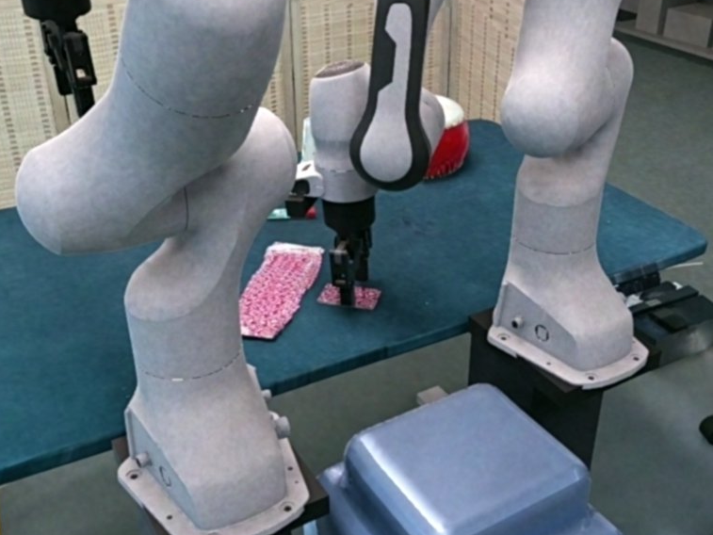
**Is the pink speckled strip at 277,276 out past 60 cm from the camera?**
yep

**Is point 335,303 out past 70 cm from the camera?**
yep

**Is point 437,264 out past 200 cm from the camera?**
nope

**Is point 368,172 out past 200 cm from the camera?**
nope

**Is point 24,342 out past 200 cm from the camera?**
nope

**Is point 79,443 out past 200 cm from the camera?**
nope

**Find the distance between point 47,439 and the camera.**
about 101 cm

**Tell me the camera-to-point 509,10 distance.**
about 195 cm

